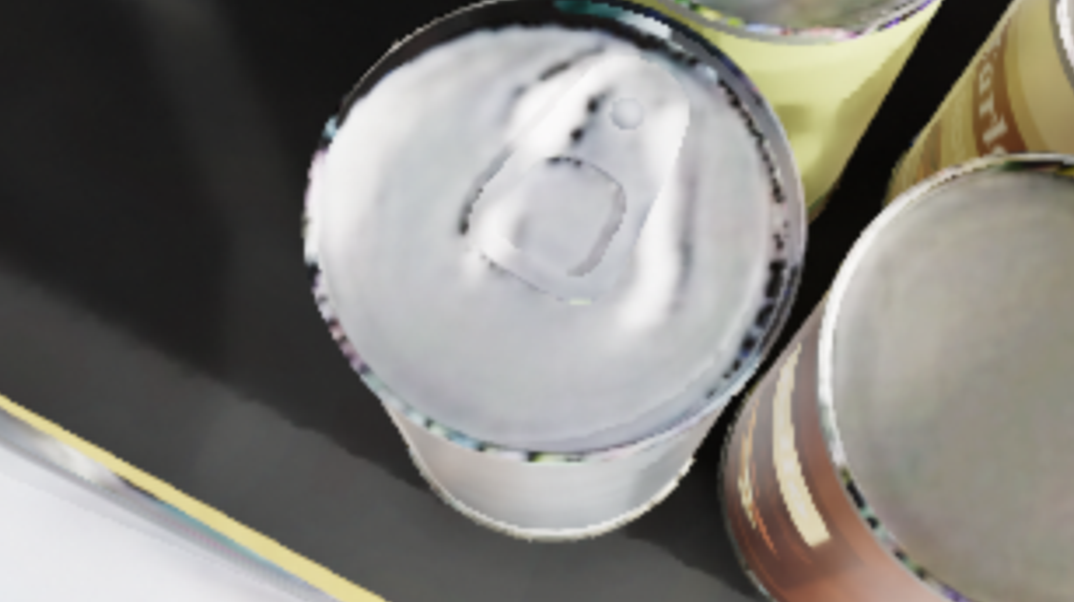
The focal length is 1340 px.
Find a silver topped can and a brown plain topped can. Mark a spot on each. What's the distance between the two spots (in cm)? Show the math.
Silver topped can: pixel (617, 201), depth ≈ 14.7 cm
Brown plain topped can: pixel (1026, 334), depth ≈ 14.8 cm
Offset across the image ≈ 4.7 cm
Depth offset = 14.8 - 14.7 = 0.1 cm
Distance = √(offset across the image² + depth offset²) = √(4.7² + 0.1²) = 4.7 cm
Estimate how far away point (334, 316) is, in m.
0.136
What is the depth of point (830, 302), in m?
0.143
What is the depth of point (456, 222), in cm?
14.4
